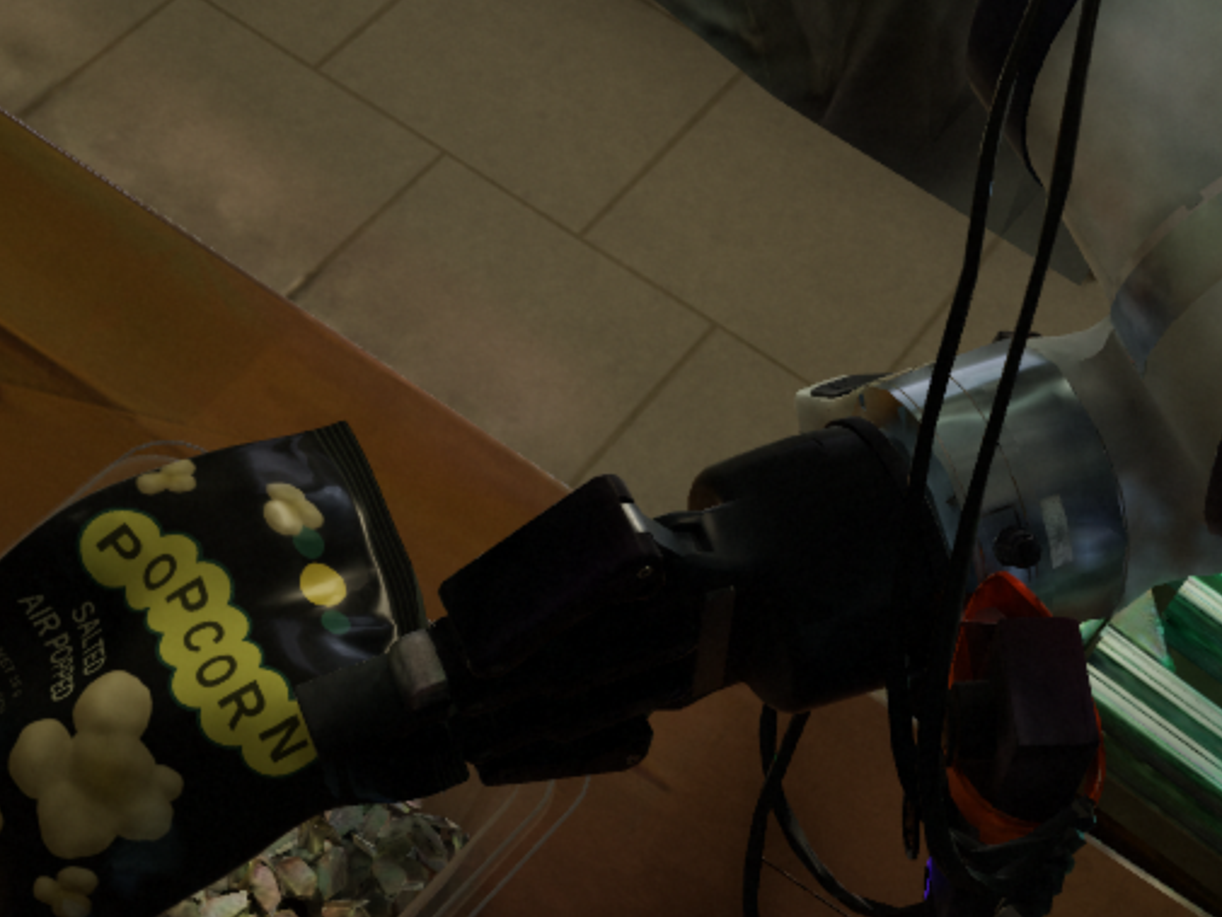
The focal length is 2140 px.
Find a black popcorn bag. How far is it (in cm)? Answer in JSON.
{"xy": [163, 690], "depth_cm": 58.0}
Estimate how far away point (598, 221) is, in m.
2.074
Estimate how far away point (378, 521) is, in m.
0.634
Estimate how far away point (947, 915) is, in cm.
63.7
